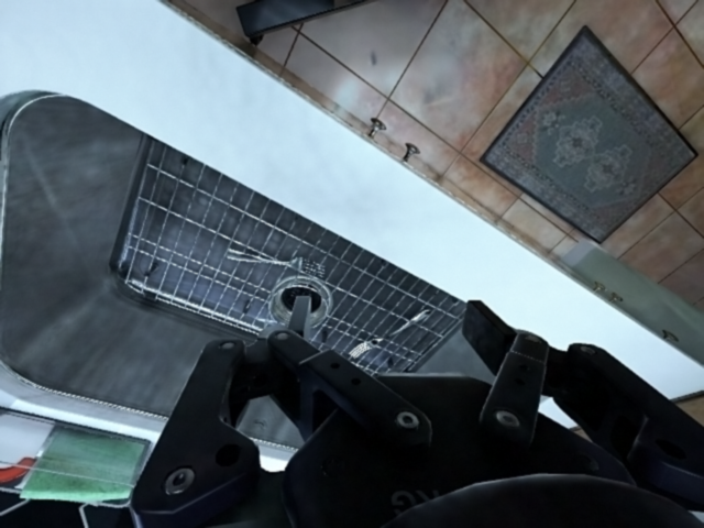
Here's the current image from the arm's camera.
[request] From the camera, how far is the steel fork at (420, 316)? No need to be exact.
[reply] 0.65 meters
[request] Distance of the green sponge at (72, 487) from the lens? No need to be exact.
[reply] 0.36 meters
[request] How far apart are the green sponge at (72, 487) and the floor mat at (603, 140) in real space, point to point? No need to be exact.
[reply] 1.72 meters
[request] 0.2 meters: is the sink bottom grid at (120, 272) farther than that from the camera? Yes or no?
[reply] yes
[request] Looking at this photo, what's the depth of the utensil at (241, 255)? No need to be exact.
[reply] 0.54 meters
[request] Could you estimate how far the floor mat at (603, 140) is from the camera? No need to be exact.
[reply] 1.16 meters
[request] How much larger is the depth of pixel (413, 52) than that of pixel (339, 436)? No need to be exact.
[reply] 0.90 meters
[request] What distance separates pixel (352, 452) from the camera? No need to be exact.
[reply] 0.07 meters
